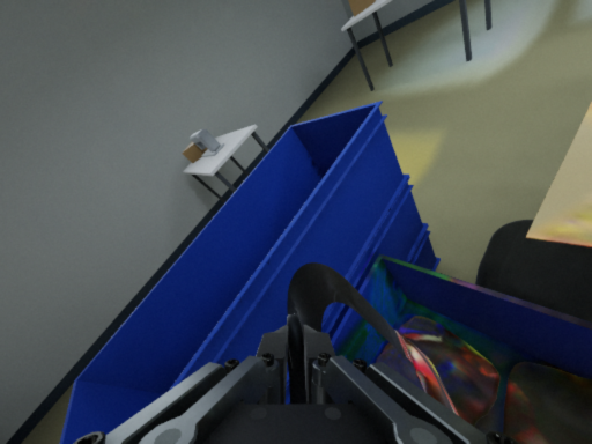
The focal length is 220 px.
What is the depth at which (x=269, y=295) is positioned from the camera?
1.937 ft

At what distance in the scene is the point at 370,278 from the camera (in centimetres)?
76.5

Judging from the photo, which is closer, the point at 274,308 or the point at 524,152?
the point at 274,308

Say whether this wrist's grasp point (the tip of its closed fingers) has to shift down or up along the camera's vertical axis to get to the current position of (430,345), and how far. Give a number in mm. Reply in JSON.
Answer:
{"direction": "down", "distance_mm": 353}

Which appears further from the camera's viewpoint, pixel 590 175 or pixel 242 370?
pixel 590 175

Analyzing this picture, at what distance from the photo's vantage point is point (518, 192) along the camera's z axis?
50.84 inches

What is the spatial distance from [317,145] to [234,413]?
1.104 m

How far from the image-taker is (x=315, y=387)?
8.5 centimetres

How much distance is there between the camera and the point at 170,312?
2.934 feet

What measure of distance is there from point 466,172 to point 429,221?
0.456m

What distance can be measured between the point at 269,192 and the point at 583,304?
118.5 cm

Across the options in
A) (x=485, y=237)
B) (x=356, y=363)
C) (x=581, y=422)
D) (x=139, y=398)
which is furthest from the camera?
(x=485, y=237)

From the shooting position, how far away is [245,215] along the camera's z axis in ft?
3.344

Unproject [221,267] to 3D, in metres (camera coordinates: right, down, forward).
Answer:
(-0.331, 0.203, 0.991)

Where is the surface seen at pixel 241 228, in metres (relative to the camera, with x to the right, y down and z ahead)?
(-0.250, 0.029, 1.016)

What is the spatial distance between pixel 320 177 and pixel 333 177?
0.610 metres

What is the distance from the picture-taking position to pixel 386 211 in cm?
85.0

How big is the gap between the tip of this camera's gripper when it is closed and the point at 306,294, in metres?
0.066

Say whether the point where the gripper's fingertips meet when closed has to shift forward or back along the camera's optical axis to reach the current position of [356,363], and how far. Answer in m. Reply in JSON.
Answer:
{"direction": "back", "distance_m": 0.072}

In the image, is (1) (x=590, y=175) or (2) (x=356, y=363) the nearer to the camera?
(2) (x=356, y=363)

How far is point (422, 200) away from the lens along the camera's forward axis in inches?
64.21

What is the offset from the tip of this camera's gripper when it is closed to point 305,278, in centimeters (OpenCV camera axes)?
(1.0, -1.4, 8.2)

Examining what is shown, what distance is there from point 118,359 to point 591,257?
1692mm

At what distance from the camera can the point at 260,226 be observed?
107.5cm

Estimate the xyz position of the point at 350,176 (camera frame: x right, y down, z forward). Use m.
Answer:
(0.173, -0.144, 0.703)

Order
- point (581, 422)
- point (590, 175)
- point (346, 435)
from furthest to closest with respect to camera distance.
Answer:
1. point (581, 422)
2. point (590, 175)
3. point (346, 435)

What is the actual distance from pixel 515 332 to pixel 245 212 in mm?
993
